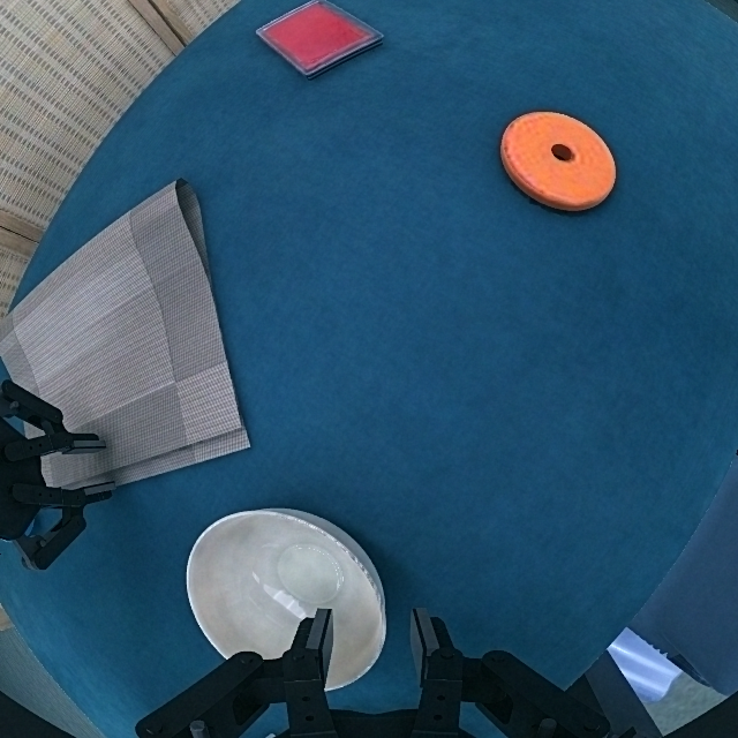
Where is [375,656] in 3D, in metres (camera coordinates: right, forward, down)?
(0.003, 0.157, 0.149)

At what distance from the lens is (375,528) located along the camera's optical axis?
22.5cm

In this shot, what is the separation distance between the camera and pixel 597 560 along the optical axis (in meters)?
0.20

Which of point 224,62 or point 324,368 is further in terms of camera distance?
point 224,62

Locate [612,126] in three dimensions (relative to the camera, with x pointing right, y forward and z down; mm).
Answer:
(200, 221, -199)

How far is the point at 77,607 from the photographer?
0.876 feet

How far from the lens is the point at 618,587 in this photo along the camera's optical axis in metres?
0.19

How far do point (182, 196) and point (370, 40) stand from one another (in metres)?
0.22

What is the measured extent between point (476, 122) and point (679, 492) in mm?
308

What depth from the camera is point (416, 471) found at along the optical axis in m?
0.22

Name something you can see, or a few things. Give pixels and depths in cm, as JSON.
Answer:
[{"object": "orange disc", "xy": [585, 189], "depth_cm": 20.7}]

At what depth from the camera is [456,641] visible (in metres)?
0.20

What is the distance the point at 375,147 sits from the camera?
0.25 metres

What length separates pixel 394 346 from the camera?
0.23 metres

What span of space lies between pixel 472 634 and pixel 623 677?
37.3cm

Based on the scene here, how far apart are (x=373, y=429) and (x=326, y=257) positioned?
4.68 inches

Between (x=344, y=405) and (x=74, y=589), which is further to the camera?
(x=74, y=589)

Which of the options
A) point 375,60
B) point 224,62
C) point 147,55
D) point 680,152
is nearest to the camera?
point 680,152
